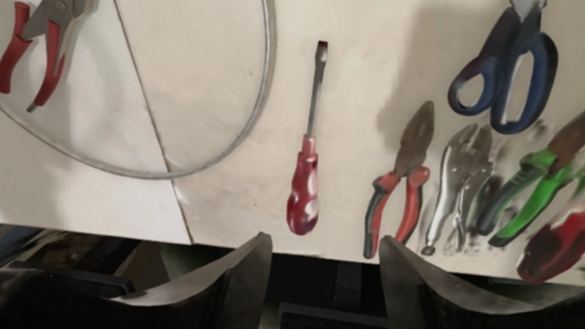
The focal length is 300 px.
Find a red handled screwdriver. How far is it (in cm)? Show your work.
Pixel: (307, 163)
Endpoints: (299, 235), (323, 41)
Apparent span = √((323 - 299)² + (235 - 41)²) = 195 px
Real span ≈ 19.6 cm
Depth = focal length · real span / apparent span = 300 · 19.6 / 195 = 30.2 cm
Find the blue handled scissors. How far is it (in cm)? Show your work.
Pixel: (510, 36)
Endpoints: (487, 37), (555, 73)
Apparent span = √((555 - 487)² + (73 - 37)²) = 77 px
Real span ≈ 6.0 cm
Depth = focal length · real span / apparent span = 300 · 6.0 / 77 = 23.4 cm
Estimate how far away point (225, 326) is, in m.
0.085
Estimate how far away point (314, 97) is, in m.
0.271
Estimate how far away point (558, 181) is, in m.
0.281
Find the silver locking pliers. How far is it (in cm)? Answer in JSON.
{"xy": [472, 170], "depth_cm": 29.1}
